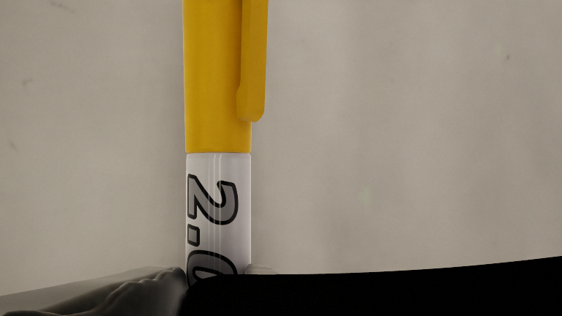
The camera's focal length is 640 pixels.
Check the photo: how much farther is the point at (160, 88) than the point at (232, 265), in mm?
63 millimetres.

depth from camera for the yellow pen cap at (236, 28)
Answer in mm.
99 millimetres.

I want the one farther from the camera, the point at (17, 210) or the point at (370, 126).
The point at (370, 126).

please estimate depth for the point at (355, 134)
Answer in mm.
171 millimetres.

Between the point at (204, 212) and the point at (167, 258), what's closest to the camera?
The point at (204, 212).

